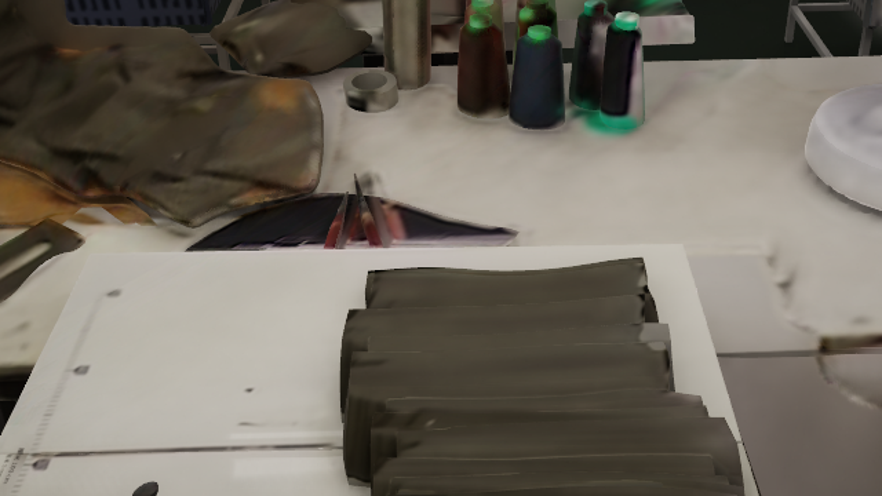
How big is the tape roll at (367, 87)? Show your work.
Actual size ≈ 6.2 cm
Opposite edges: (344, 95), (396, 87)
Apparent size = √((396 − 344)² + (95 − 87)²) = 53 px
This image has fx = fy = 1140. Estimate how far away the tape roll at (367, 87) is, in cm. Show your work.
Distance = focal length × actual size / apparent size = 1140 × 6.2 / 53 = 133.4 cm
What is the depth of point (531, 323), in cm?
82.4
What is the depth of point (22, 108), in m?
1.228
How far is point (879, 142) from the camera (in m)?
1.151
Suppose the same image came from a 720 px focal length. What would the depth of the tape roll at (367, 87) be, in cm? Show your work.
Distance = focal length × actual size / apparent size = 720 × 6.2 / 53 = 84.2 cm
